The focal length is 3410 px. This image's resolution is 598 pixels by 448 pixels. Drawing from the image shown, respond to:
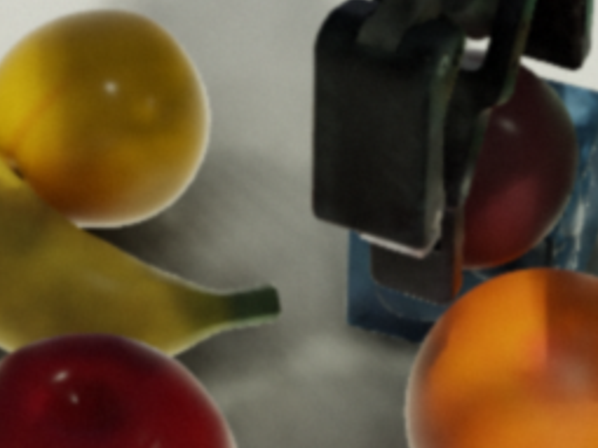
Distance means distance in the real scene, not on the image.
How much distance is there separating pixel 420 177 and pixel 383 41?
0.034 metres

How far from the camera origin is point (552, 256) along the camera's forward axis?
0.857 m

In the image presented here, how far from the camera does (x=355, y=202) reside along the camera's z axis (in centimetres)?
74.8

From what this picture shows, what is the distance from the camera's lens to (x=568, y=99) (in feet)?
2.902

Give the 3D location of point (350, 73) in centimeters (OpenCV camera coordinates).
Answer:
(1.1, -3.2, 72.1)

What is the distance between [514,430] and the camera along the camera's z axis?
804 millimetres

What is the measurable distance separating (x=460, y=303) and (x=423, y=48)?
0.424ft

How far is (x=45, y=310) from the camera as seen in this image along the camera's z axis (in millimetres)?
869

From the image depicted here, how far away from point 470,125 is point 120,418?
0.357 ft

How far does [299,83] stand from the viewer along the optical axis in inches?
37.84

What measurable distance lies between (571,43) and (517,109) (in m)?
0.038

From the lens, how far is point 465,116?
761 mm

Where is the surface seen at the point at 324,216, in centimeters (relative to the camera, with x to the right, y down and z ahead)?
(0.6, -0.2, 75.6)

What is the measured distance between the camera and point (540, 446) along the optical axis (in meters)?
0.802
